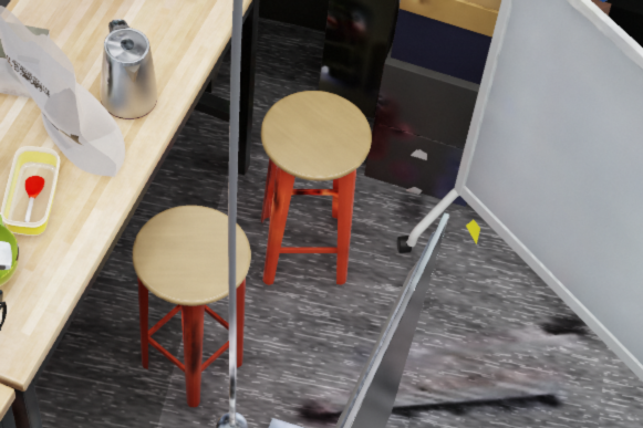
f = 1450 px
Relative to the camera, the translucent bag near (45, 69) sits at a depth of 3.6 m.
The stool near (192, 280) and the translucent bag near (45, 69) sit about 0.8 m from each other.
